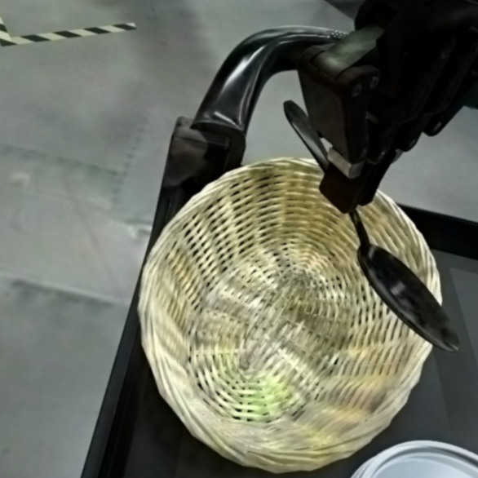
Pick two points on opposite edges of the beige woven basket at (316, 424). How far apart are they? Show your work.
Real span ~ 16.7 cm
Opposite edges: (189, 199), (350, 455)
Apparent span = sqrt((350 - 189)**2 + (455 - 199)**2) = 302 px
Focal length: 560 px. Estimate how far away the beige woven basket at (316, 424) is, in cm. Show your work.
Distance = focal length * real span / apparent span = 560 * 16.7 / 302 = 31.0 cm
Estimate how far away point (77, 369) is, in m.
1.215
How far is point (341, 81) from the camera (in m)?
0.213
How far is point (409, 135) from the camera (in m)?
0.273
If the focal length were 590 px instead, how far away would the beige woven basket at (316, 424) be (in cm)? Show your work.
Distance = focal length * real span / apparent span = 590 * 16.7 / 302 = 32.6 cm
